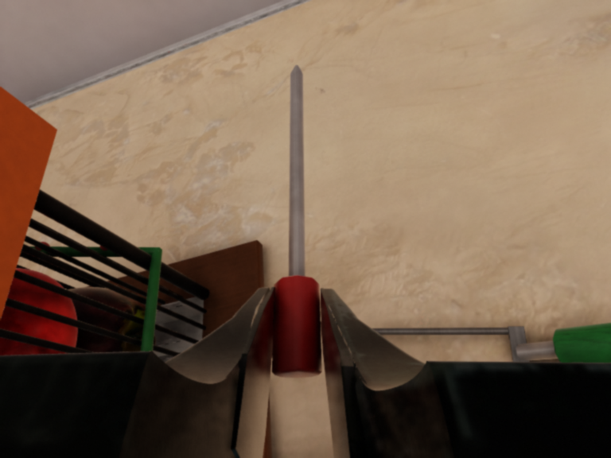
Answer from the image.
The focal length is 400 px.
1. Estimate the extra distance from the camera to the narrow fork at (591, 338) compared with the rod at (289, 314). A rough figure will do. Reply in plain English.
I'd say 4 centimeters.
2. which one closer to camera, pixel (204, 23) or pixel (492, 171)? Reply in plain English.
The closer one is pixel (492, 171).
3. In terms of distance from the camera, by what margin does the black barred tower at (215, 295) exceed pixel (24, 132)? A rough figure will do. Reply in plain English.
12 centimeters more distance.
4. How far does the camera sit from pixel (532, 97)? A rough figure will do. Reply in plain English.
Pixel (532, 97) sits about 29 centimeters away.
5. which is deeper pixel (188, 136) or pixel (32, 83)
Reply in plain English.
Pixel (32, 83) sits farther back.
6. Say whether pixel (36, 111) is located less than 30 centimeters from the camera that shot this.
nope
7. If you measured straight from the black barred tower at (215, 295) to the rod at (289, 314) with a ruler, what would you get? A rough figure will do. Reply in plain English.
16 centimeters or so.
